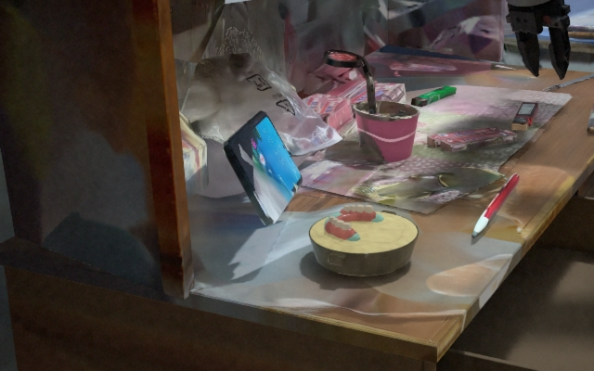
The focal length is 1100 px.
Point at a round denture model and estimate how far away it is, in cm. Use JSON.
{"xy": [352, 239], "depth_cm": 88.1}
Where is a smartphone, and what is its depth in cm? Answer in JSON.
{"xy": [275, 186], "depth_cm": 93.7}
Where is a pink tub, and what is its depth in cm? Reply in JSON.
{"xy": [398, 141], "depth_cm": 112.7}
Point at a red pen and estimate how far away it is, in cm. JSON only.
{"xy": [484, 222], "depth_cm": 95.8}
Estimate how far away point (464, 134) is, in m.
1.188
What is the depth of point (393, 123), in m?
1.118
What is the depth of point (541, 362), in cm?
93.2
